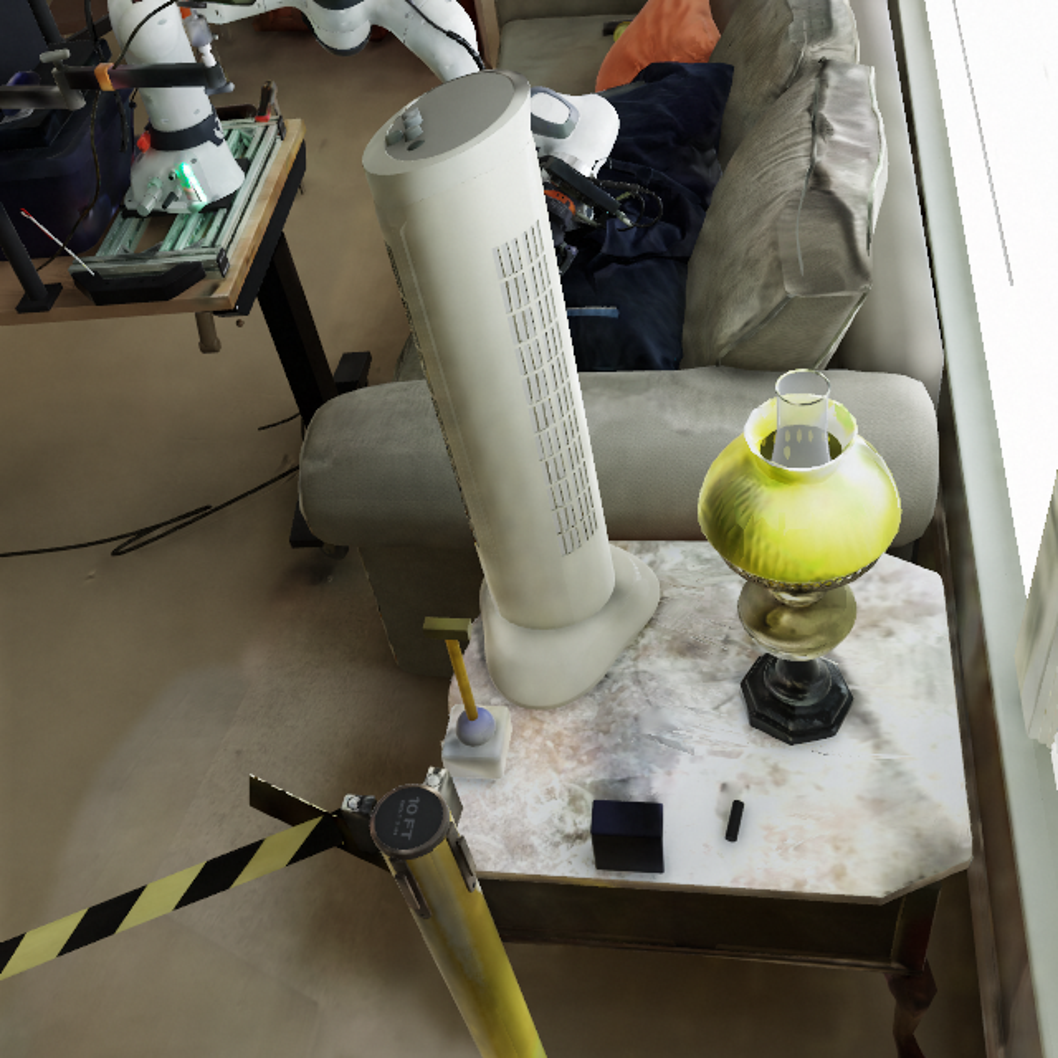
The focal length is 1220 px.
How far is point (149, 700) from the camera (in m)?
2.412
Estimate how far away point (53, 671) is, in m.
2.499
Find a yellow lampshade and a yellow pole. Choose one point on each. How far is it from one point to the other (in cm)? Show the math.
Yellow lampshade: pixel (734, 500), depth ≈ 123.5 cm
Yellow pole: pixel (409, 835), depth ≈ 95.9 cm
Offset across the image ≈ 40.5 cm
Depth offset = 123.5 - 95.9 = 27.6 cm
Total distance = √(offset across the image² + depth offset²) = √(40.5² + 27.6²) = 49.0 cm
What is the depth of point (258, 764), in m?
2.269
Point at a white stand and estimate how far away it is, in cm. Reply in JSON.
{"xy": [483, 754], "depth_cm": 148.2}
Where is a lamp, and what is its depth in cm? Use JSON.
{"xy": [774, 700], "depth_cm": 149.5}
